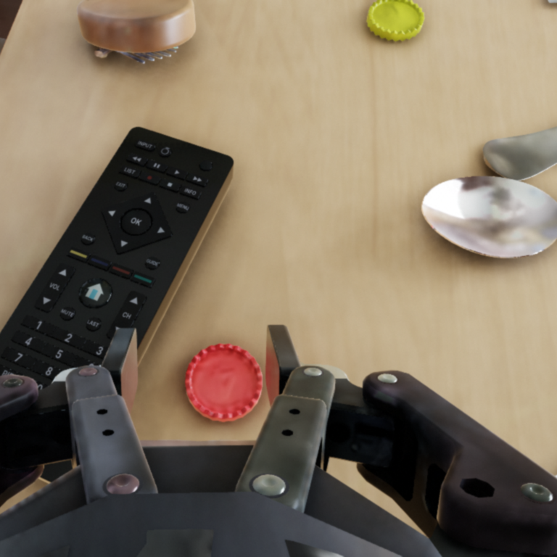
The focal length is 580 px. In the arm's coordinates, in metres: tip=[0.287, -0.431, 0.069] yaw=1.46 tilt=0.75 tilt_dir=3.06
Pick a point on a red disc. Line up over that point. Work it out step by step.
Red disc: pixel (221, 368)
Where the gripper would land: (205, 389)
Error right in the image ~ 0.006 m
Error up in the image ~ 0.009 m
Image right, in the arm's axes = (cos(yaw), sin(yaw)) = (cos(1.46), sin(1.46)) = (0.111, 0.994)
Image up, in the arm's axes = (-sin(yaw), cos(yaw)) = (-0.994, 0.111)
Move = error right * image right + error up * image up = 0.006 * (0.111, 0.994) + 0.009 * (-0.994, 0.111) = (-0.008, 0.007) m
New position = tip + move = (0.287, -0.431) + (-0.008, 0.007) = (0.279, -0.424) m
Length of the move = sqrt((-0.008)**2 + 0.007**2) = 0.011 m
Lined up before the move (within 0.02 m)? 0.011 < 0.02, so yes
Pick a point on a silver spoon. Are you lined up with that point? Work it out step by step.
Silver spoon: pixel (485, 210)
Where the gripper would land: (205, 389)
Error right in the image ~ 0.134 m
Error up in the image ~ 0.087 m
Image right, in the arm's axes = (cos(yaw), sin(yaw)) = (cos(1.46), sin(1.46)) = (0.111, 0.994)
Image up, in the arm's axes = (-sin(yaw), cos(yaw)) = (-0.994, 0.111)
Move = error right * image right + error up * image up = 0.134 * (0.111, 0.994) + 0.087 * (-0.994, 0.111) = (-0.072, 0.143) m
New position = tip + move = (0.287, -0.431) + (-0.072, 0.143) = (0.215, -0.288) m
Length of the move = sqrt((-0.072)**2 + 0.143**2) = 0.160 m
Lined up (within 0.02 m)? 0.160 >= 0.02, so no
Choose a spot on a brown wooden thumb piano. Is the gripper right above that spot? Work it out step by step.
Brown wooden thumb piano: pixel (168, 21)
Where the gripper would land: (205, 389)
Error right in the image ~ -0.020 m
Error up in the image ~ 0.189 m
Image right, in the arm's axes = (cos(yaw), sin(yaw)) = (cos(1.46), sin(1.46)) = (0.111, 0.994)
Image up, in the arm's axes = (-sin(yaw), cos(yaw)) = (-0.994, 0.111)
Move = error right * image right + error up * image up = -0.020 * (0.111, 0.994) + 0.189 * (-0.994, 0.111) = (-0.190, 0.001) m
New position = tip + move = (0.287, -0.431) + (-0.190, 0.001) = (0.097, -0.430) m
Length of the move = sqrt((-0.190)**2 + 0.001**2) = 0.190 m
Lined up (within 0.02 m)? 0.190 >= 0.02, so no
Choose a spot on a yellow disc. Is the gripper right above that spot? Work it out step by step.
Yellow disc: pixel (385, 23)
Where the gripper would land: (205, 389)
Error right in the image ~ 0.103 m
Error up in the image ~ 0.219 m
Image right, in the arm's axes = (cos(yaw), sin(yaw)) = (cos(1.46), sin(1.46)) = (0.111, 0.994)
Image up, in the arm's axes = (-sin(yaw), cos(yaw)) = (-0.994, 0.111)
Move = error right * image right + error up * image up = 0.103 * (0.111, 0.994) + 0.219 * (-0.994, 0.111) = (-0.206, 0.127) m
New position = tip + move = (0.287, -0.431) + (-0.206, 0.127) = (0.081, -0.304) m
Length of the move = sqrt((-0.206)**2 + 0.127**2) = 0.242 m
Lined up (within 0.02 m)? 0.242 >= 0.02, so no
